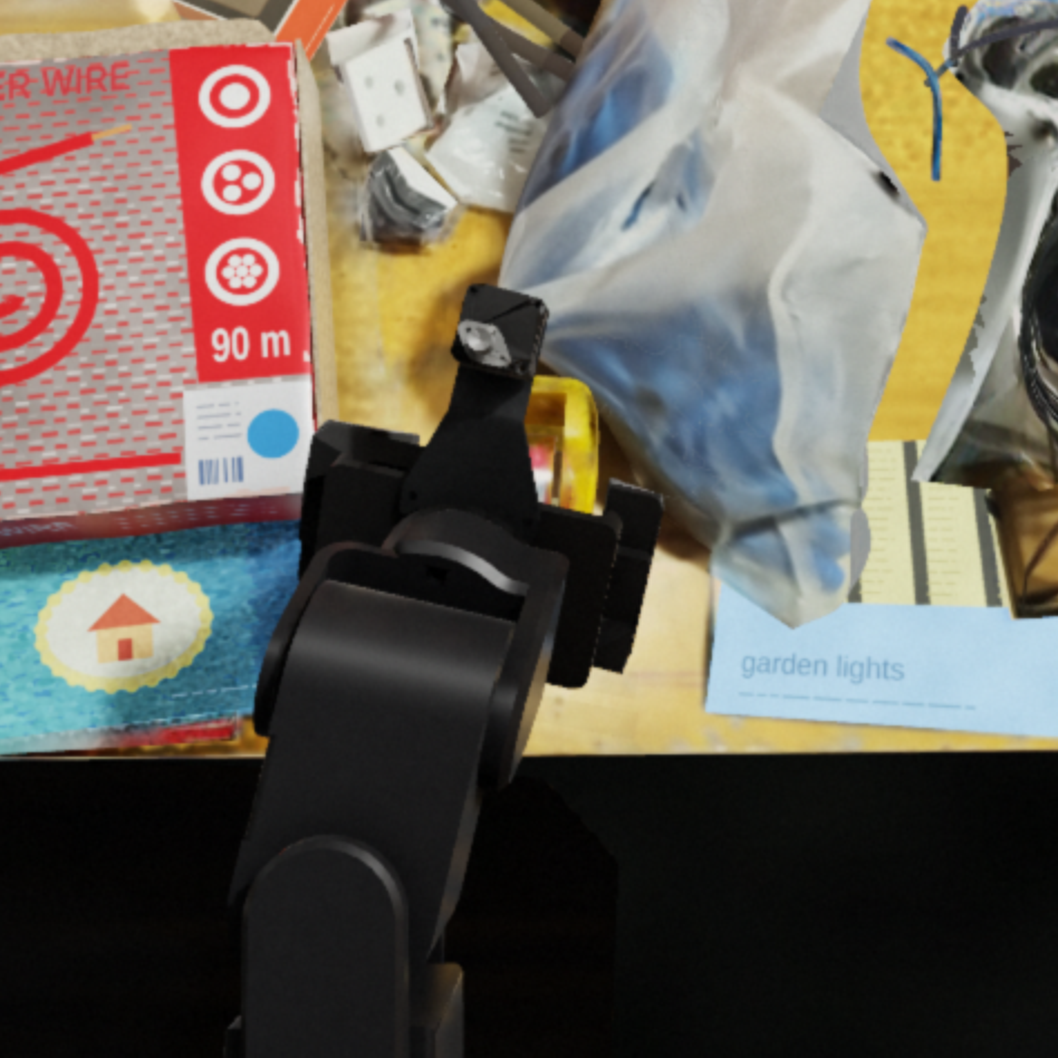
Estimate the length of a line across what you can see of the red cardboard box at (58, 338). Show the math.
Actual size ≈ 23.9 cm
Edge pixels: (40, 33), (71, 539)
Size in pixels = √((71 − 40)² + (539 − 33)²) = 507 px
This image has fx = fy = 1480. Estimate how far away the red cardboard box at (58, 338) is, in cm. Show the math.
Distance from the camera = focal length × actual size / size in pixels = 1480 × 23.9 / 507 = 69.8 cm
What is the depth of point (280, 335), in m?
0.656
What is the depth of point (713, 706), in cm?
67.5
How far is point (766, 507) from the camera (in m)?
0.658
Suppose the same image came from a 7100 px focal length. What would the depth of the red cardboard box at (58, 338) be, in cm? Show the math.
Distance from the camera = focal length × actual size / size in pixels = 7100 × 23.9 / 507 = 334.7 cm
